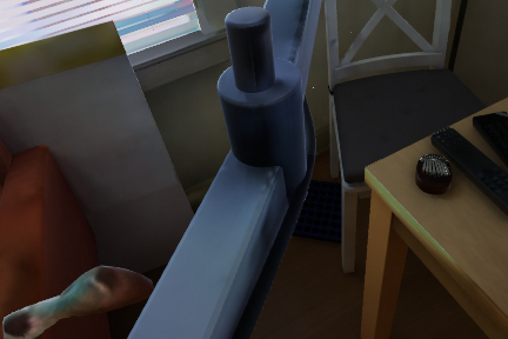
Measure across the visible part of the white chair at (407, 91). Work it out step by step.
Real span ≈ 39.9 cm
Opposite edges: (329, 95), (470, 89)
Span in the image = √((470 - 329)² + (95 - 89)²) = 141 px
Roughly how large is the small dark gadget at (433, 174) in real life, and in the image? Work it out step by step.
Real span ≈ 6.5 cm
Opposite edges: (433, 154), (433, 195)
Span in the image = 195 - 154 = 41 px
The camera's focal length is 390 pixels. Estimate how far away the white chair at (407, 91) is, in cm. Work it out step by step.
Depth = focal length × real span / span in the image = 390 × 39.9 / 141 = 110.4 cm
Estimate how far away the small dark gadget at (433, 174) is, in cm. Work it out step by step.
Depth = focal length × real span / span in the image = 390 × 6.5 / 41 = 61.8 cm
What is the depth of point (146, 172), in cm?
114.3
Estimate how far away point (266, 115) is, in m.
0.10
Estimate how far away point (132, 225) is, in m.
1.23
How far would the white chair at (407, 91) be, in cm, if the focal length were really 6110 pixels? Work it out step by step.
Depth = focal length × real span / span in the image = 6110 × 39.9 / 141 = 1729.0 cm
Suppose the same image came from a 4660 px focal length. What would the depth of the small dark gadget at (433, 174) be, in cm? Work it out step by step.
Depth = focal length × real span / span in the image = 4660 × 6.5 / 41 = 738.8 cm
